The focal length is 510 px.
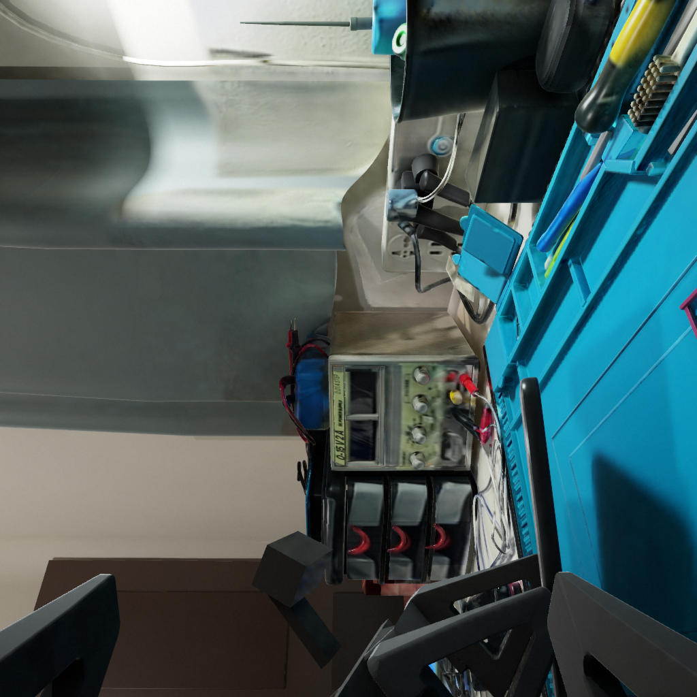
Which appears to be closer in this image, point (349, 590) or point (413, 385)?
point (413, 385)

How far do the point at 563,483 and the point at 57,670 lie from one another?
1.024 ft

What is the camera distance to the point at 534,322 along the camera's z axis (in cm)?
36.3

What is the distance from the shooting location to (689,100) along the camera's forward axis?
20.6cm

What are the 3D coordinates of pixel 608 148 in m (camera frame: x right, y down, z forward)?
(0.133, -0.102, 0.262)

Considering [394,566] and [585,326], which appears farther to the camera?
[394,566]

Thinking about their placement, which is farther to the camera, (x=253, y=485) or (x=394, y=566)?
(x=253, y=485)

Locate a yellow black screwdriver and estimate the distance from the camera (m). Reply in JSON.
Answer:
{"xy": [618, 71], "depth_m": 0.235}

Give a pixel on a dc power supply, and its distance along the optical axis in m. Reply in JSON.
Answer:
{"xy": [410, 358], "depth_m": 0.525}

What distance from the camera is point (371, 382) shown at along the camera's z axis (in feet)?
1.741

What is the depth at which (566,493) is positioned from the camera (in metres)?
0.326

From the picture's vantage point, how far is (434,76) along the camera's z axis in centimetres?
33.4

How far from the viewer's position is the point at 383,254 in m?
0.588

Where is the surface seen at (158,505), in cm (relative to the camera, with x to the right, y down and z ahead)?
(-58.4, 48.2, 157.7)

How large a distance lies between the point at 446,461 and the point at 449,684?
25.4cm

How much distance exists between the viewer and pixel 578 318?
0.302m

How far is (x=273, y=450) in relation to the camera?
47.50 inches

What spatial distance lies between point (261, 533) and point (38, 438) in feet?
3.061

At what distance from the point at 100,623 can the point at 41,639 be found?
0.021 meters
